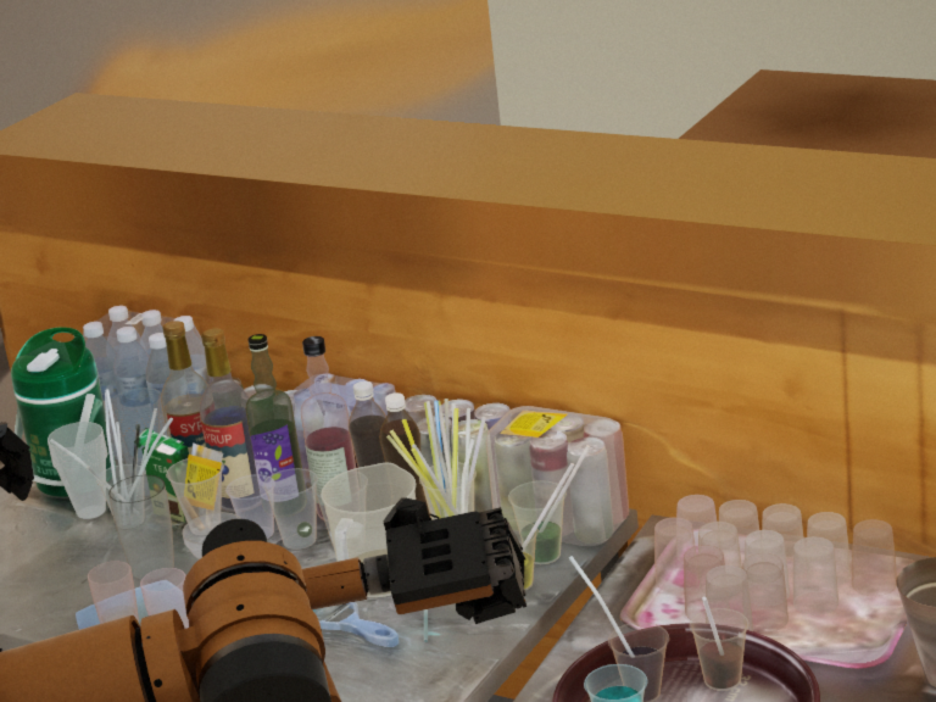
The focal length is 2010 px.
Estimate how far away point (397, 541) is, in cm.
245.2
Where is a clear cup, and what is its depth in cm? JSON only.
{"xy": [137, 536], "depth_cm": 286.4}
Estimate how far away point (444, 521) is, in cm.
246.8
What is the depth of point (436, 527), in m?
2.461
